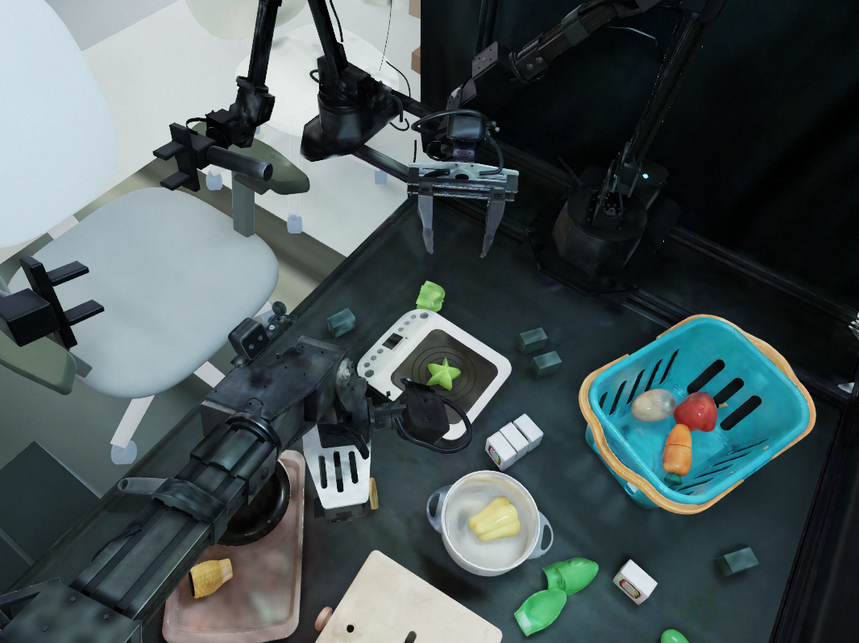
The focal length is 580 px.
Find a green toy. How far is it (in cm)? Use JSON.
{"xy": [539, 616], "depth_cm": 66.5}
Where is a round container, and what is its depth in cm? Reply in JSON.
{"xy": [475, 484], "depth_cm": 73.1}
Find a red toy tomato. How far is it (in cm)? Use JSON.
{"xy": [699, 418], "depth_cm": 76.8}
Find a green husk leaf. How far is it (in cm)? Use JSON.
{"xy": [587, 571], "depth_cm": 68.5}
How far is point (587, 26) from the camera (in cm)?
68.0
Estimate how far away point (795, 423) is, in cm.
68.5
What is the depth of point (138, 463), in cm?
75.4
